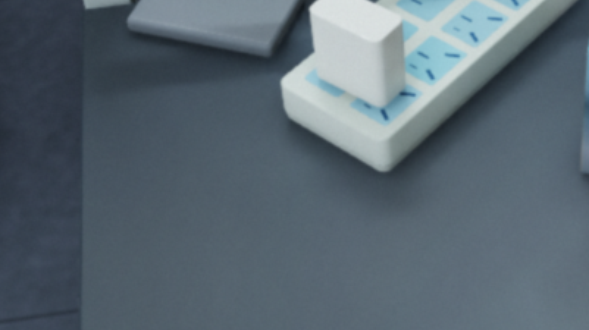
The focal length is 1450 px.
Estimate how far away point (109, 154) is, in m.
0.926
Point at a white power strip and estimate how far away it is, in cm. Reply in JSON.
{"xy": [475, 18], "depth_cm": 96.6}
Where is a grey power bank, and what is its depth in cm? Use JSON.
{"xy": [237, 0], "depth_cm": 101.2}
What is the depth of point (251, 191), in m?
0.903
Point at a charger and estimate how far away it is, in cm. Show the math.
Location: (372, 65)
Edges: (311, 22), (405, 69)
Span in the image = √((405 − 311)² + (69 − 22)²) = 105 px
Real span ≈ 6.5 cm
Distance from the camera = focal length × real span / span in the image = 1450 × 6.5 / 105 = 89.8 cm
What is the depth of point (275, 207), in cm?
89.3
